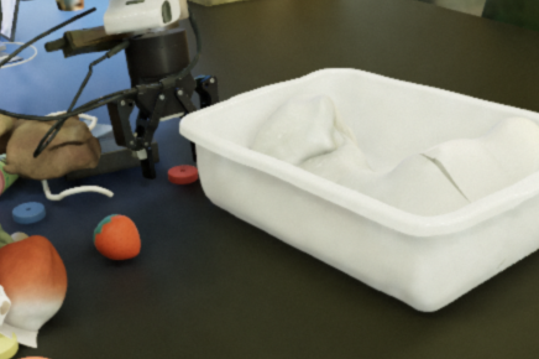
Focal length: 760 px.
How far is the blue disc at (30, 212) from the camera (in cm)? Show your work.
Actual span ≈ 3.7 cm
Edges: (12, 212), (45, 212)
Apparent span = 45 − 12 = 33 px
Distance = focal length × actual span / apparent span = 760 × 3.7 / 33 = 85.2 cm
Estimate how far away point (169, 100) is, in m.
0.902
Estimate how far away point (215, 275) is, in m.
0.739
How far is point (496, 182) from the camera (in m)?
0.708
